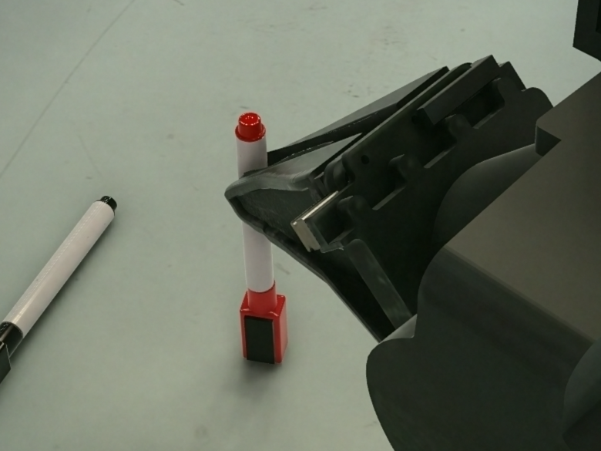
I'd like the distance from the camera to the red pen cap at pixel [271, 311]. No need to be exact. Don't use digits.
Fifty-five centimetres
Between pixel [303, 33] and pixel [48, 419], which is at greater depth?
Pixel [303, 33]
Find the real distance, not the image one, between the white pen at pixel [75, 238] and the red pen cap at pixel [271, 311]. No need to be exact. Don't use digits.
Nine centimetres
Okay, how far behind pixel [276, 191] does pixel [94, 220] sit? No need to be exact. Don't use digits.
Eleven centimetres
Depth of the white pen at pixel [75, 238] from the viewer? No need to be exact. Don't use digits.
Fifty-nine centimetres
